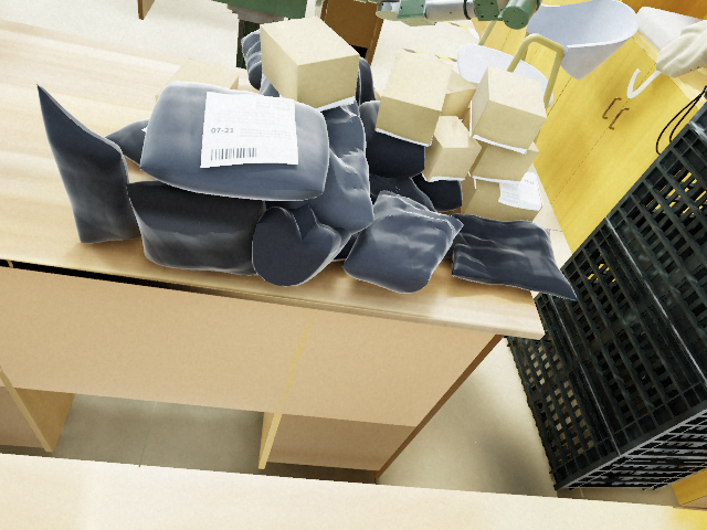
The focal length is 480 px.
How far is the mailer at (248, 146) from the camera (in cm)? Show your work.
True span ≈ 20.3 cm
Endpoints: (147, 128), (329, 161)
Apparent span = √((329 − 147)² + (161 − 128)²) = 185 px
Depth = focal length × true span ÷ apparent span = 480 × 20.3 ÷ 185 = 52.7 cm
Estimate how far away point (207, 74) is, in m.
0.768
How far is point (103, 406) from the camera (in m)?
1.230
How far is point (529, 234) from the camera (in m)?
0.798
